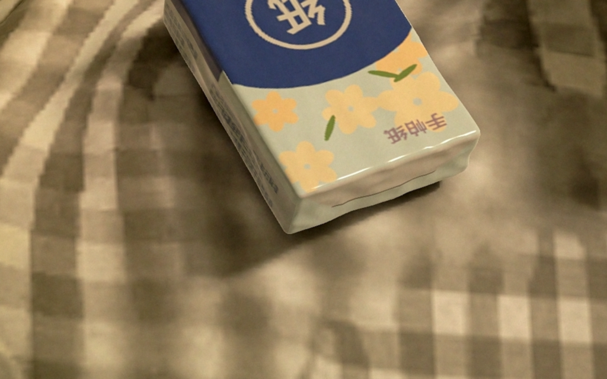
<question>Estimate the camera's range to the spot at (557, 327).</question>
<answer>16.5 inches</answer>
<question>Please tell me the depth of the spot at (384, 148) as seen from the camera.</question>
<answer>15.2 inches</answer>
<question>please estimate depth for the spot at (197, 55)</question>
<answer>15.9 inches</answer>
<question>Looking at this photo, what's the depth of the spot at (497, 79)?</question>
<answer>16.7 inches</answer>
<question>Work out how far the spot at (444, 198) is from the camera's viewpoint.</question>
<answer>16.2 inches</answer>
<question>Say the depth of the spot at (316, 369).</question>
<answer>15.9 inches</answer>
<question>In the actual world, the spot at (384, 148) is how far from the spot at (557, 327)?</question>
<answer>2.9 inches</answer>
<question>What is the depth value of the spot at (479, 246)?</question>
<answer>16.3 inches</answer>
